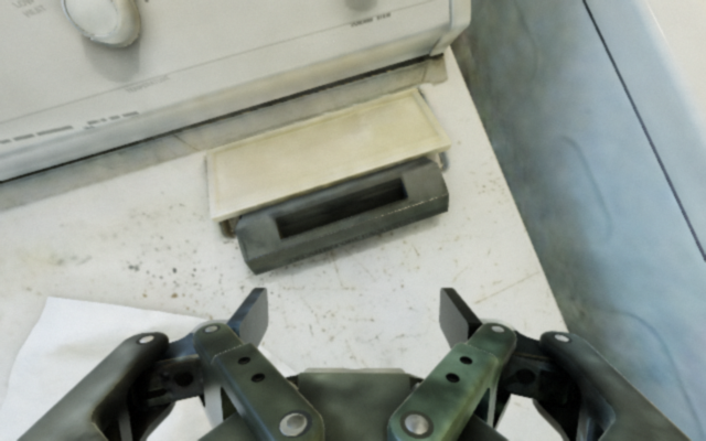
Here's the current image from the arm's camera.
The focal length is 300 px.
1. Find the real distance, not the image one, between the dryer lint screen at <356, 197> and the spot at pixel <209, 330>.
Around 172 mm.
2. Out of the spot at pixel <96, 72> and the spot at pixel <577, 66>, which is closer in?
It looks like the spot at pixel <96, 72> is nearer.
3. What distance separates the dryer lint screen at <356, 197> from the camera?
258 mm, roughly.
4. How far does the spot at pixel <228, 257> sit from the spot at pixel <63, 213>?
Roughly 164 mm.
